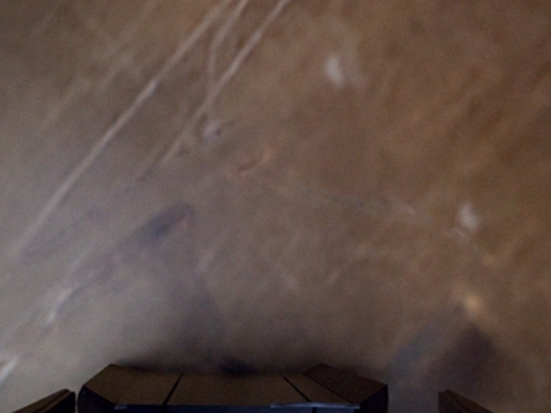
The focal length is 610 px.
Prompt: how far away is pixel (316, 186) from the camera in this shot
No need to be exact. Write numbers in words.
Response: Six inches.

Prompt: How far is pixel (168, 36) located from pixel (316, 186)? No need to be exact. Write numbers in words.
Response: Two inches.

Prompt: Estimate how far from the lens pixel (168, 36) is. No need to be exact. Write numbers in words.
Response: Six inches.

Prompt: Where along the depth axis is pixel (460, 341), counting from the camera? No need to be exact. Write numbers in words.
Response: Six inches.

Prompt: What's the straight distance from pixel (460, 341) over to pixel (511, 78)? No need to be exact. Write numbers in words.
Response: Three inches.

